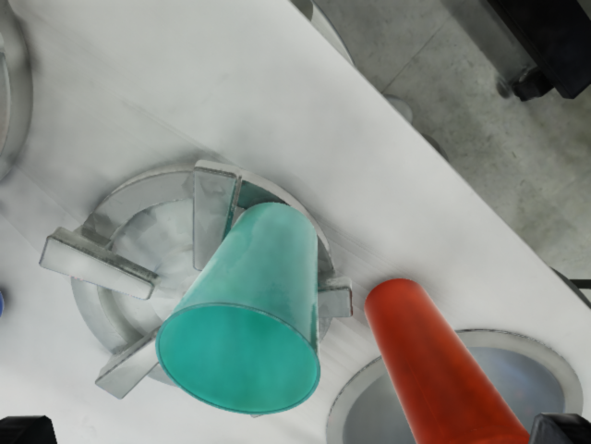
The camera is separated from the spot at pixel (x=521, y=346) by 7.7 in.
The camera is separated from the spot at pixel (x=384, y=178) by 6.3 in.
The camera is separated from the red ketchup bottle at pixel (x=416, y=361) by 5.2 in.
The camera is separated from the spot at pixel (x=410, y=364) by 5.3 in.
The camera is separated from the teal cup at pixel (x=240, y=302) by 3.5 in.
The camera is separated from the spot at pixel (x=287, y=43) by 5.4 in.
